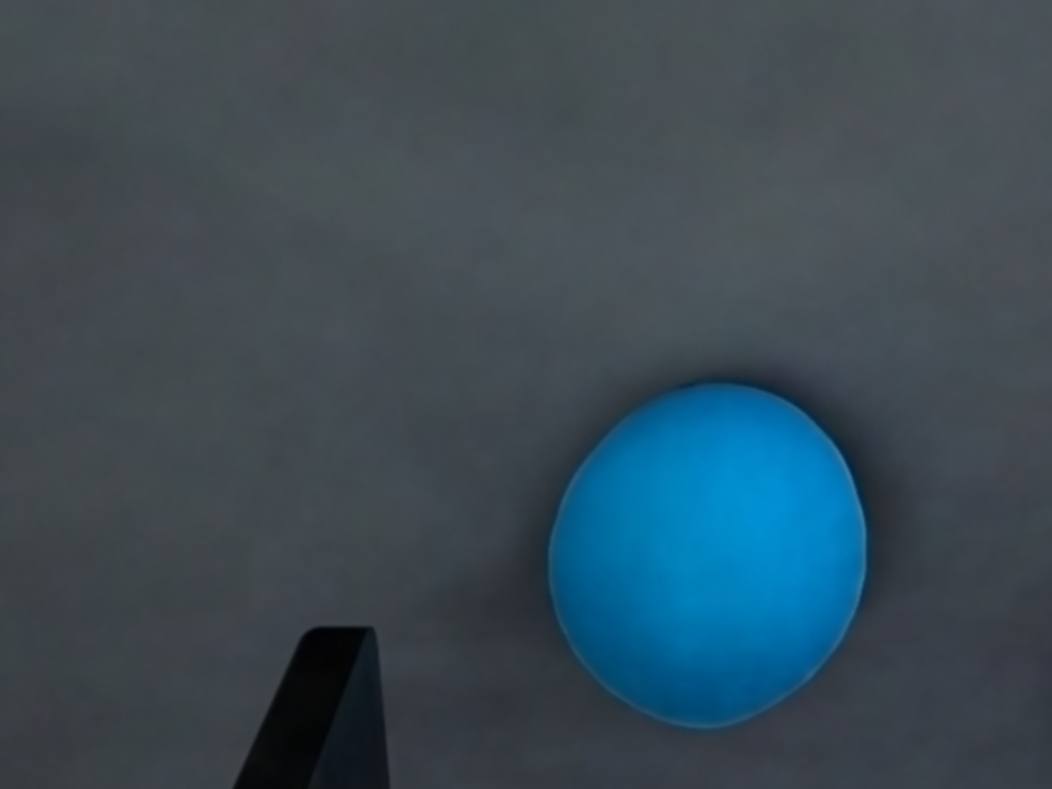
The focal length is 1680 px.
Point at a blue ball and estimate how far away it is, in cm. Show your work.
Pixel: (738, 535)
Opposite edges: (591, 673), (827, 437)
Size in the image = √((827 - 591)² + (673 - 437)²) = 334 px
Physical size ≈ 3.4 cm
Distance from the camera = focal length × physical size / size in the image = 1680 × 3.4 / 334 = 17.1 cm
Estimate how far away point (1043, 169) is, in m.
0.165
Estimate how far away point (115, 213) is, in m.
0.167
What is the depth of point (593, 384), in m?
0.178
